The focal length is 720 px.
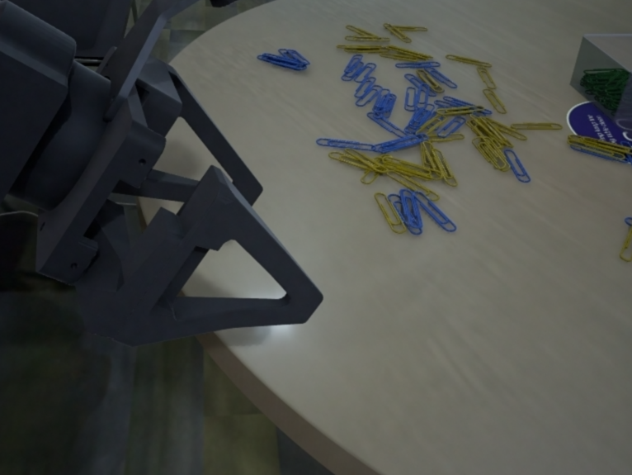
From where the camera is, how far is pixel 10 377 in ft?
4.352

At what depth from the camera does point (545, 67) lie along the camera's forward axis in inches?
30.30

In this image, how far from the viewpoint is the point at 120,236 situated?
0.900ft

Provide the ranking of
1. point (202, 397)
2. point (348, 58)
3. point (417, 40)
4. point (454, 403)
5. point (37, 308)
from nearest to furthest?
1. point (454, 403)
2. point (348, 58)
3. point (417, 40)
4. point (202, 397)
5. point (37, 308)

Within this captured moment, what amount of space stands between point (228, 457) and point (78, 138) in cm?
105.7

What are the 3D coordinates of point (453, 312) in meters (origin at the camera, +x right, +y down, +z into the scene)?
(0.085, 0.047, 0.449)

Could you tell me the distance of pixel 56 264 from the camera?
0.823 ft

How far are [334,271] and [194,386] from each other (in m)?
0.939

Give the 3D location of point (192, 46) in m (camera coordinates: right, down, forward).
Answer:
(-0.126, -0.194, 0.732)

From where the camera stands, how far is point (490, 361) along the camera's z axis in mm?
419

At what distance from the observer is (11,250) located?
1.600 m

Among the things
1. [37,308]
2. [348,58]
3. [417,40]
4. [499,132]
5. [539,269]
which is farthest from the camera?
[37,308]

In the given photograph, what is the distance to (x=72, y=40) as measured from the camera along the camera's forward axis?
0.869 ft

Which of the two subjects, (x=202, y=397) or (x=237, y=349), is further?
(x=202, y=397)

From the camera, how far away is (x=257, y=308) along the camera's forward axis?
0.278 metres

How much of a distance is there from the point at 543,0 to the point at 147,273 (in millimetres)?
861

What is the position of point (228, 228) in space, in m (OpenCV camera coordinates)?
(-0.029, -0.003, 0.242)

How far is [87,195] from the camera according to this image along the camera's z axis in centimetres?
24.3

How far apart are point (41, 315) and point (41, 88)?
1317 millimetres

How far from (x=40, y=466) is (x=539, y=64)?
0.977 metres

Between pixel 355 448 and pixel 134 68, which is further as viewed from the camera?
pixel 355 448

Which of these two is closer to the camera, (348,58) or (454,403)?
(454,403)

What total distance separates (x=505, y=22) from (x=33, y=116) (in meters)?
0.743
